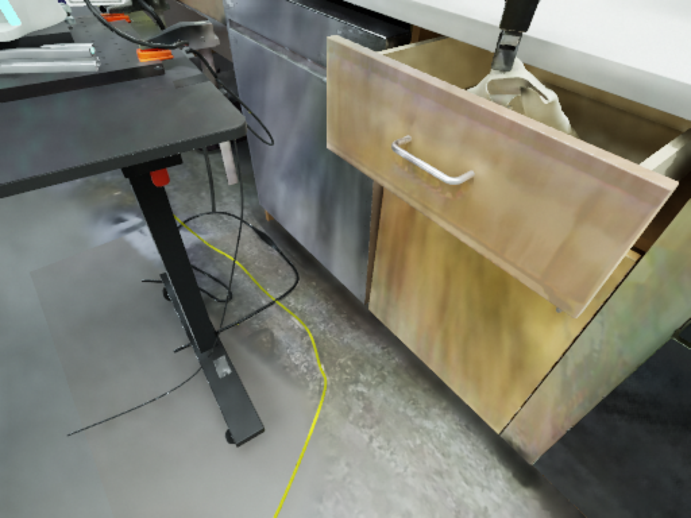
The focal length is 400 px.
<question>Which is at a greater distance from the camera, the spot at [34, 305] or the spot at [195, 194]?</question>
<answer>The spot at [195, 194] is farther.</answer>
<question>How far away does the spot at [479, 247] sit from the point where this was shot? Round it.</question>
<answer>About 50 cm.</answer>
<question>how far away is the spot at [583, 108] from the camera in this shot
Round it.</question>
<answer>Around 71 cm.</answer>
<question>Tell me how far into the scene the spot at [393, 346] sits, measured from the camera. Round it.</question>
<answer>It's roughly 117 cm from the lens.</answer>
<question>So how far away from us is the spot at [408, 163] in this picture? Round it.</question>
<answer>It's about 53 cm away.</answer>
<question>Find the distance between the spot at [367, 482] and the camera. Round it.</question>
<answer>Depth: 91 cm.</answer>
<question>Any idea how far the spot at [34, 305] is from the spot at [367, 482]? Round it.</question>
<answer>Somewhere around 112 cm.</answer>
